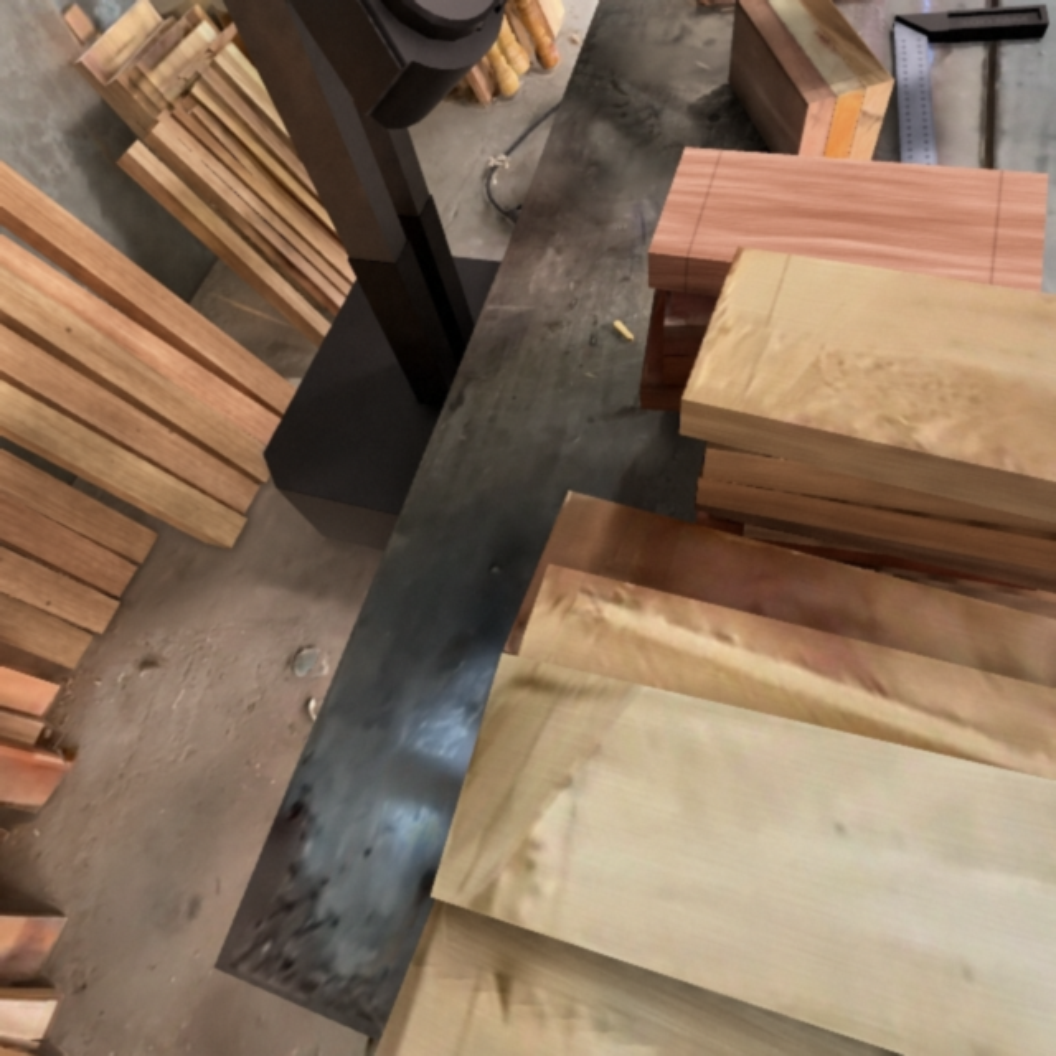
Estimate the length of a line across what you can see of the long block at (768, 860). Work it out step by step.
Actual size ≈ 8.0 cm
Edges: (737, 999), (801, 722)
Apparent size = √((801 − 737)² + (999 − 722)²) = 284 px
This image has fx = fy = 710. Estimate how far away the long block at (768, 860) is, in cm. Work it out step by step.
Depth = focal length × actual size ÷ apparent size = 710 × 8.0 ÷ 284 = 20.0 cm
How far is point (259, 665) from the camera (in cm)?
141.5
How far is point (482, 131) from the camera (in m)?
2.06
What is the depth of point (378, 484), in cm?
126.6
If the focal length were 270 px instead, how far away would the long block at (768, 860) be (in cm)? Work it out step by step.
Depth = focal length × actual size ÷ apparent size = 270 × 8.0 ÷ 284 = 7.6 cm
